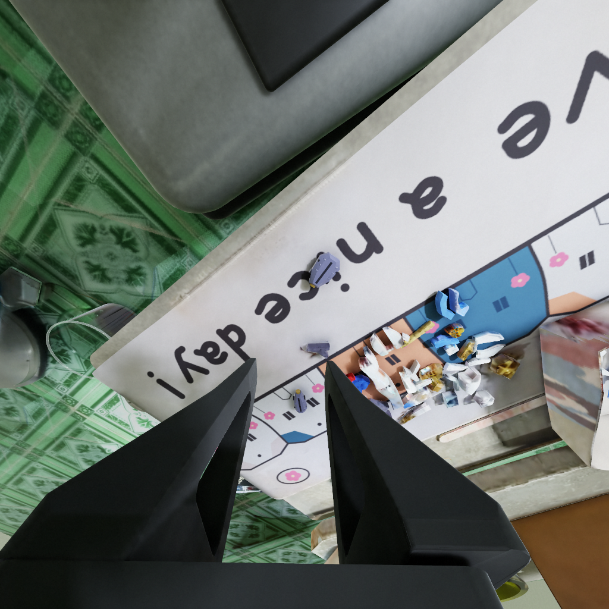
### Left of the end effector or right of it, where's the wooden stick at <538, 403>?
right

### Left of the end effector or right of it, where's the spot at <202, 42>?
left

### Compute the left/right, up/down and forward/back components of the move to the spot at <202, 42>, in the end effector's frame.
left 6.4 cm, up 16.6 cm, forward 14.4 cm

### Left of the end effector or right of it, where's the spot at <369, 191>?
right

